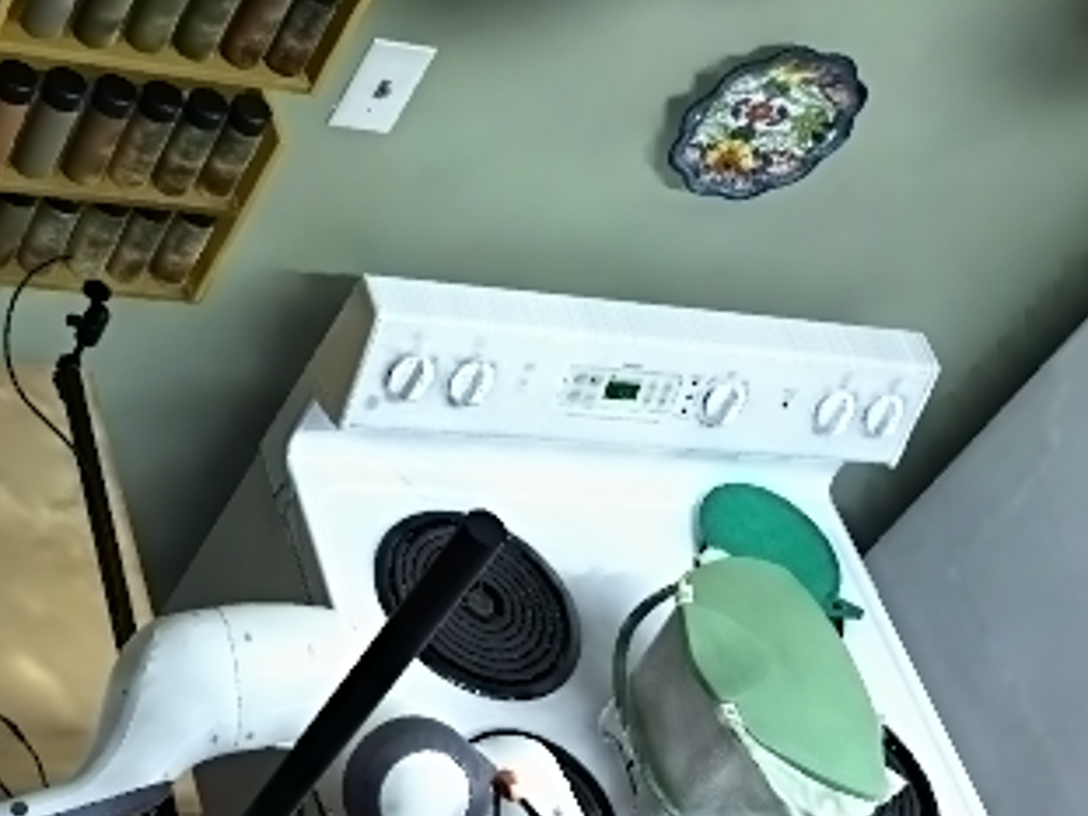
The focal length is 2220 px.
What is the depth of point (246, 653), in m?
1.634
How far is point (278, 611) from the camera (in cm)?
167.0
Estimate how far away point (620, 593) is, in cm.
249.1
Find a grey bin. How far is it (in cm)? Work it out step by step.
Location: (729, 653)
Endpoints: (623, 763), (849, 653)
Size in pixels = √((849 - 623)² + (763 - 653)²) = 251 px
Physical size ≈ 25.4 cm
Distance from the camera = focal length × physical size / size in pixels = 2220 × 25.4 / 251 = 224.7 cm
